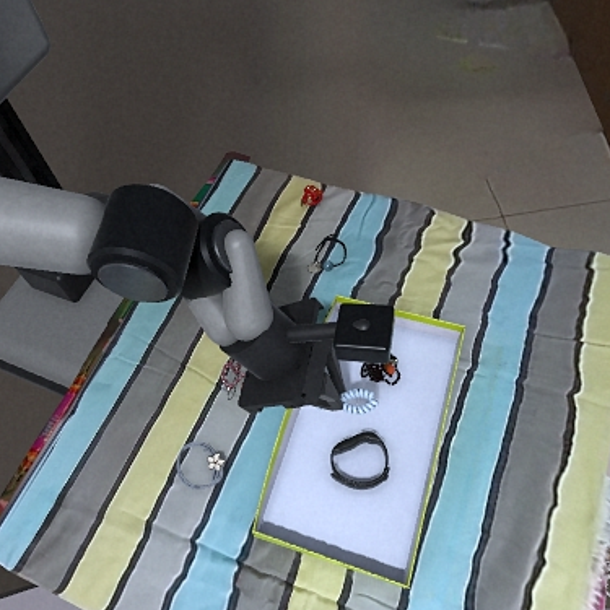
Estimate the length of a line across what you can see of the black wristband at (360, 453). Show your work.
Physical size ≈ 5.8 cm
Endpoints: (360, 433), (360, 489)
Size in the image = 489 - 433 = 56 px
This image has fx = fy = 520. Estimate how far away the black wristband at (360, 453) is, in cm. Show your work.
Depth = focal length × physical size / size in the image = 520 × 5.8 / 56 = 53.9 cm
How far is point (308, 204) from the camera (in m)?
0.711
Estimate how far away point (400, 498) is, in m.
0.522
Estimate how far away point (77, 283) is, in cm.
106.8
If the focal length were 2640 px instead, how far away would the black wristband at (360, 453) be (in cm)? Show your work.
Depth = focal length × physical size / size in the image = 2640 × 5.8 / 56 = 273.4 cm
